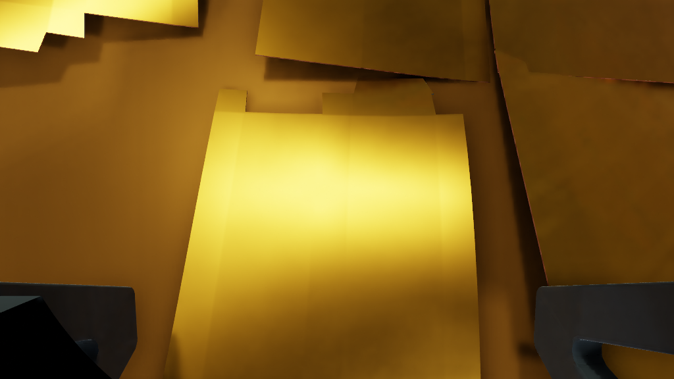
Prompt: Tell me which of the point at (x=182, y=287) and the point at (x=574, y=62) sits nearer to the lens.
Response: point at (x=182, y=287)

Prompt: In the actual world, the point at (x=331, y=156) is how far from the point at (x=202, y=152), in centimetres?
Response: 4.3

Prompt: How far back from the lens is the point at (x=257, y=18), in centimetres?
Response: 14.8

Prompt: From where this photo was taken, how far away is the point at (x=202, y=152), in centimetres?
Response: 13.0

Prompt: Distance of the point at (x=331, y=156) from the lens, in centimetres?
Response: 12.5

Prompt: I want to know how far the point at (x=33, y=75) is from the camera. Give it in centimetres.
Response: 13.9

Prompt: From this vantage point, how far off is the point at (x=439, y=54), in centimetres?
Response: 14.1

